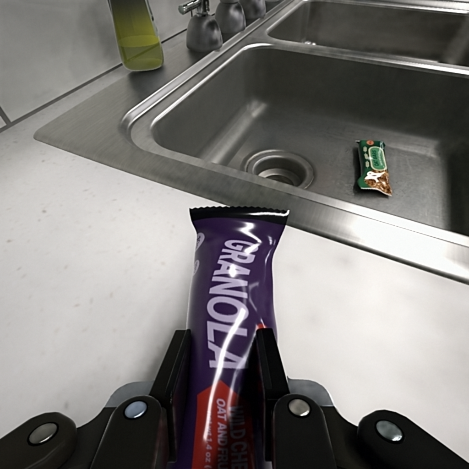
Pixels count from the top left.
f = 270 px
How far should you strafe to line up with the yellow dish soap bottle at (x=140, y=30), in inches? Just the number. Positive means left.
4.6
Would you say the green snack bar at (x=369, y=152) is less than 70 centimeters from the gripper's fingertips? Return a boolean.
True
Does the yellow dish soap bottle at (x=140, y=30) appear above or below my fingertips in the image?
Above
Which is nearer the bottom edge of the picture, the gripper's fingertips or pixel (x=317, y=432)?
Pixel (x=317, y=432)
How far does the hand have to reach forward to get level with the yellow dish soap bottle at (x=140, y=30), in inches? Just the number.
11.5
